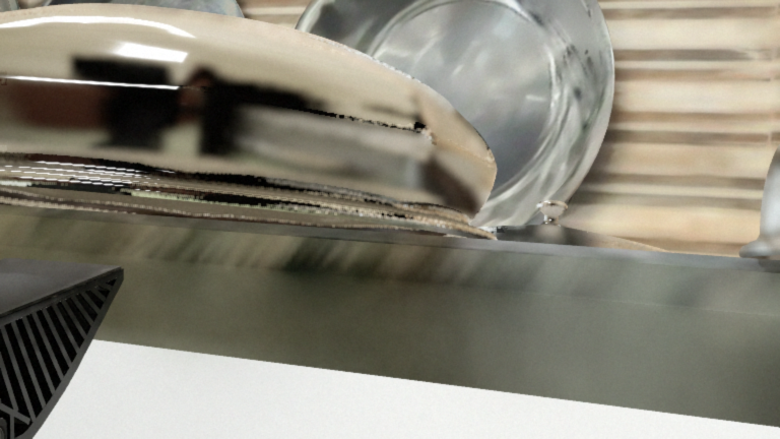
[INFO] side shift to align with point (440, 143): right: 7.5 centimeters
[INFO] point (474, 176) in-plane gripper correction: right: 8.2 centimeters; down: 2.1 centimeters
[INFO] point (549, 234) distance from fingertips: 30.7 centimeters
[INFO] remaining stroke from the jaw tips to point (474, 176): 5.2 centimeters
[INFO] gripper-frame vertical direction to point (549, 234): down
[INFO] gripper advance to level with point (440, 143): 2.9 centimeters
